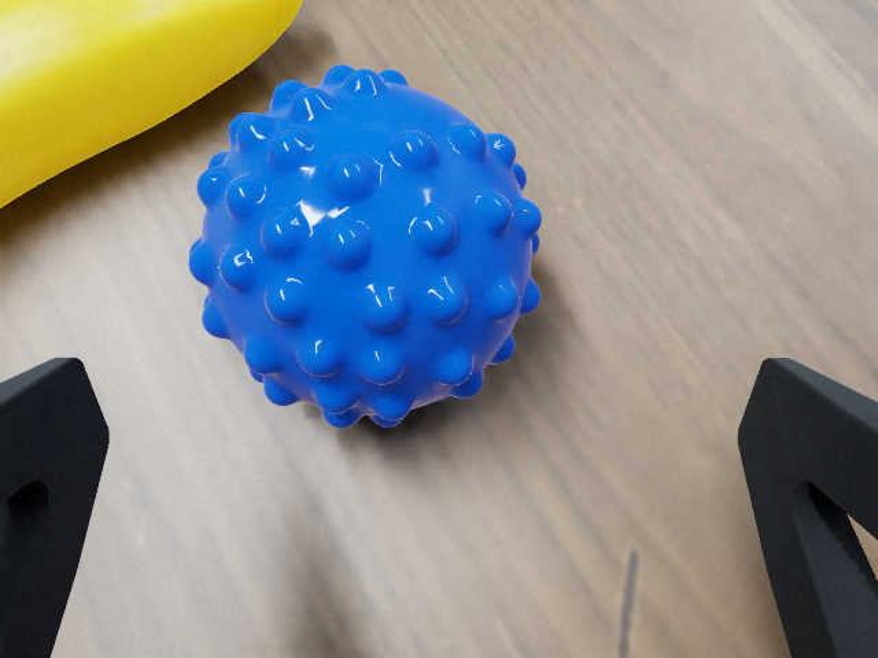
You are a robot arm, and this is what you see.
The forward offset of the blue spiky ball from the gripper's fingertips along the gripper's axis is twenty-one millimetres.
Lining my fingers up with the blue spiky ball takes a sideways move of two millimetres left.
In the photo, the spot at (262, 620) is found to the left of the gripper.
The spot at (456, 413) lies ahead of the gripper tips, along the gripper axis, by forty-three millimetres.
